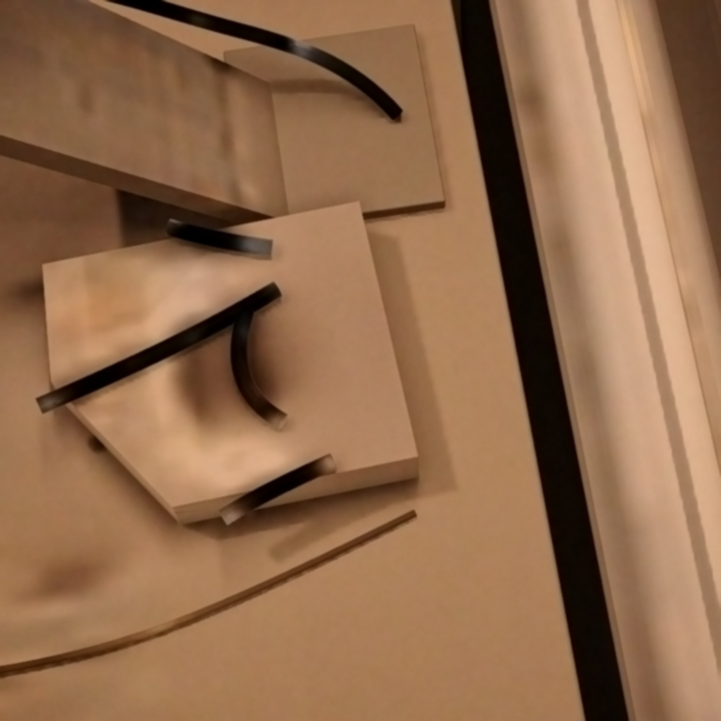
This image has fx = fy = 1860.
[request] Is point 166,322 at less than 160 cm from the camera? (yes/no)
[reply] yes
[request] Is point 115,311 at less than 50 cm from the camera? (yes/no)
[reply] no
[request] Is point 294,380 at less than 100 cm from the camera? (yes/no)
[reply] yes
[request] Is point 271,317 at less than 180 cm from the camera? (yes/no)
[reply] yes
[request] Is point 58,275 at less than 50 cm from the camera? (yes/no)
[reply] no
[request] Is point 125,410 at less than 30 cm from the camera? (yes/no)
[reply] no
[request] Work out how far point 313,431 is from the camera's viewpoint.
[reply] roughly 77.2 cm
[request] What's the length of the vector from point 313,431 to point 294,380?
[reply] roughly 2.4 cm
